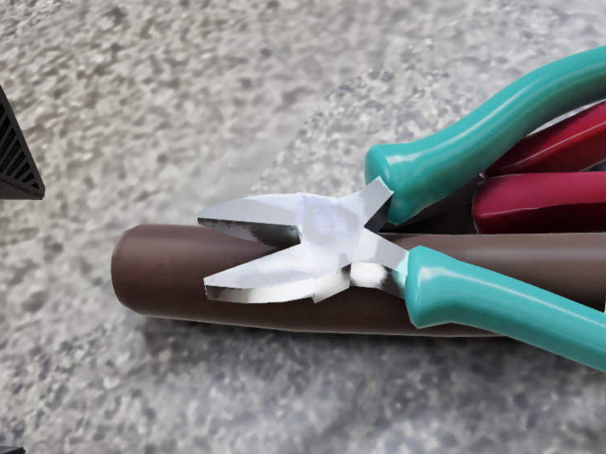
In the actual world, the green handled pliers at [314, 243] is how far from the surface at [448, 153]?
43 mm.
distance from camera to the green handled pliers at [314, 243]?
192 mm.
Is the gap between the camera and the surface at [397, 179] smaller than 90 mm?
No.
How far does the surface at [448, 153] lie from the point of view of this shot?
207 mm.
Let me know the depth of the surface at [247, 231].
199 mm.
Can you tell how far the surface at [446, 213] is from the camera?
221 mm.
